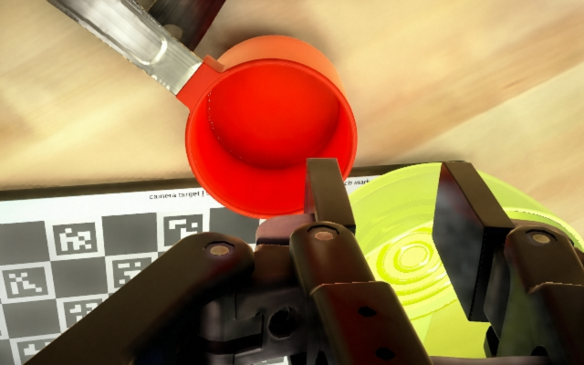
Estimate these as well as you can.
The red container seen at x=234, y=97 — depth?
Approximately 9.5 inches.
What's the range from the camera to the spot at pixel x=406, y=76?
Approximately 10.2 inches.
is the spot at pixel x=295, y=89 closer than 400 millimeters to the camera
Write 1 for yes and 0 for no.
1
